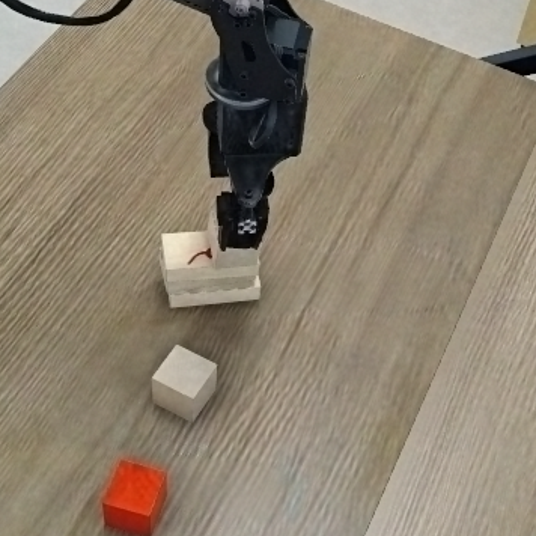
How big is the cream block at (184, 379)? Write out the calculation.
Real size ≈ 4.0 cm
Endpoints: (170, 410), (197, 355)
Apparent size = √((197 − 170)² + (410 − 355)²) = 61 px
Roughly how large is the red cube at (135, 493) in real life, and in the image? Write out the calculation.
Real size ≈ 4.2 cm
Endpoints: (123, 531), (145, 465)
Apparent size = √((145 − 123)² + (531 − 465)²) = 70 px
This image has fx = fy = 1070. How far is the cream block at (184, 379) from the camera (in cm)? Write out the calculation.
Distance from the camera = focal length × real size / apparent size = 1070 × 4.0 / 61 = 70.2 cm
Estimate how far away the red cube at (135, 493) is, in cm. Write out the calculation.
Distance from the camera = focal length × real size / apparent size = 1070 × 4.2 / 70 = 64.2 cm
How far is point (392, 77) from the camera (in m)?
0.899
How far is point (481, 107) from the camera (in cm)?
89.3
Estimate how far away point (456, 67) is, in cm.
91.9
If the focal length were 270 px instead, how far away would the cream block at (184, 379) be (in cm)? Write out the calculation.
Distance from the camera = focal length × real size / apparent size = 270 × 4.0 / 61 = 17.7 cm
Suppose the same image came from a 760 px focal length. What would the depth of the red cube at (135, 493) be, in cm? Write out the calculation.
Distance from the camera = focal length × real size / apparent size = 760 × 4.2 / 70 = 45.6 cm
